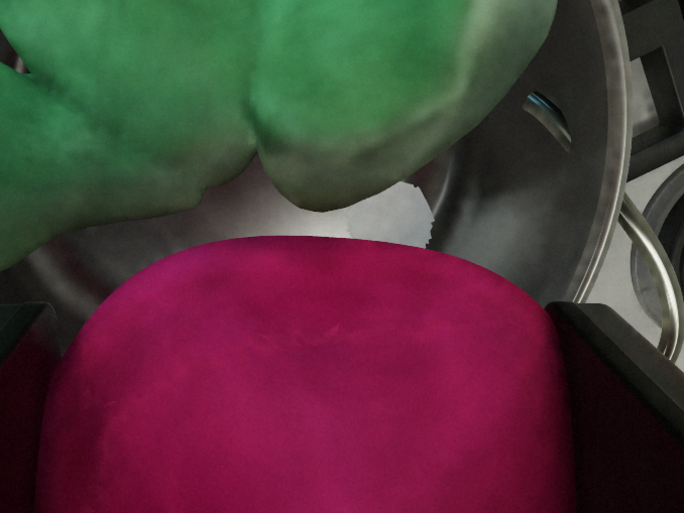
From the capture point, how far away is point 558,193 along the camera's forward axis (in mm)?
144

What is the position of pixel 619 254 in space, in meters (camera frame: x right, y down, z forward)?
(0.079, 0.000, 0.222)

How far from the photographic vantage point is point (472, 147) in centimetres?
17.9

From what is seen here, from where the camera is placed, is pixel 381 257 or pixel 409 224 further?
pixel 409 224

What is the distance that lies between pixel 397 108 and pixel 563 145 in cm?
6.8

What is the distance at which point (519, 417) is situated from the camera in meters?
0.073

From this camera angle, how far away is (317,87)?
8.2 centimetres

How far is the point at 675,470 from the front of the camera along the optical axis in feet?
0.185

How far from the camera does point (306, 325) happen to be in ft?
0.235

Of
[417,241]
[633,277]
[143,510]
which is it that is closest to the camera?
[143,510]

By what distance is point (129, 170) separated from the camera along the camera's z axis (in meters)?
0.085

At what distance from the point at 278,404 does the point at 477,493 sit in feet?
0.065

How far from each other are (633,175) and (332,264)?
15.1 centimetres

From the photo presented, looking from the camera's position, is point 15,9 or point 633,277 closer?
point 15,9

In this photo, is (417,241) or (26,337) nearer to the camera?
(26,337)

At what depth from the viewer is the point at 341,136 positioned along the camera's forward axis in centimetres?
8.3

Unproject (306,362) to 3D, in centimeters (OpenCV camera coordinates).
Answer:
(-0.3, 1.0, 7.0)

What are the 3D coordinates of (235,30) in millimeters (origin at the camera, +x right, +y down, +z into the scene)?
(-12, -25, 85)

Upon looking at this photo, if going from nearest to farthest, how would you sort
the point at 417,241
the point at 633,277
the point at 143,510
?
the point at 143,510, the point at 417,241, the point at 633,277

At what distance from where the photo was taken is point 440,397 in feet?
0.232

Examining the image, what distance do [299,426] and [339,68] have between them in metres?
0.038

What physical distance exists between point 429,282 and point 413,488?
21 millimetres

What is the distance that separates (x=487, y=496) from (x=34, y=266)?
0.136 m
